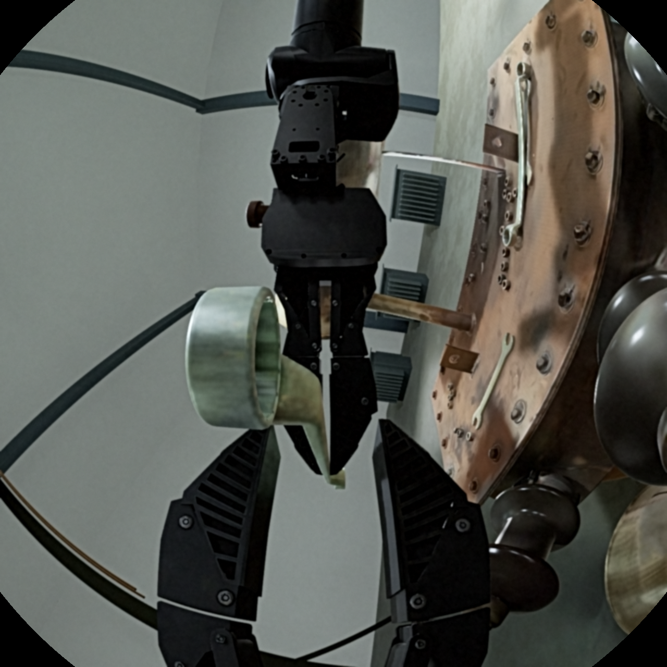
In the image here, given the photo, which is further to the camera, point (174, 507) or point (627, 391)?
point (627, 391)

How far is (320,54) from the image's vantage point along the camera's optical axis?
17.8 cm

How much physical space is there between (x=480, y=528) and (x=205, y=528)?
84mm

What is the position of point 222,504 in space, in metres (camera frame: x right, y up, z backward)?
(-0.035, -0.054, -0.076)

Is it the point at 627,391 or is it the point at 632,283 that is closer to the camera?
the point at 627,391

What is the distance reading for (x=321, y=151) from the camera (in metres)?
0.160

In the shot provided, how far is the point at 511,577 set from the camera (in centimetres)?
16.5

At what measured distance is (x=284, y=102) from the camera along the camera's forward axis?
169mm

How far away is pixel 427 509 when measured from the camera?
0.075 meters

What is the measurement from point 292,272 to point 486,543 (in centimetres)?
18.2

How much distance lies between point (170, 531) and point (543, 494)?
35.8cm

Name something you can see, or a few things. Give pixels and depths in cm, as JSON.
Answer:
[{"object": "silver open end wrench", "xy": [505, 355], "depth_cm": 33.9}, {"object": "silver double ring wrench", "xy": [508, 237], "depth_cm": 34.2}, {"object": "small brown bracket plate", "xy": [502, 150], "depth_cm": 30.2}]

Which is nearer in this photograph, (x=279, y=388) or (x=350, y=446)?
(x=279, y=388)

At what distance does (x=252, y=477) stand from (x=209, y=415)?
0.186 ft

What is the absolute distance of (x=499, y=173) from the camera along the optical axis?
0.381 metres

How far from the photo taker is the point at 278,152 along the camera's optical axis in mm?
157

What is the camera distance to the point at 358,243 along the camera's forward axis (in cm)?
17.3

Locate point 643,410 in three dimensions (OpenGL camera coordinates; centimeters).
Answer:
(16.5, -4.1, -8.7)
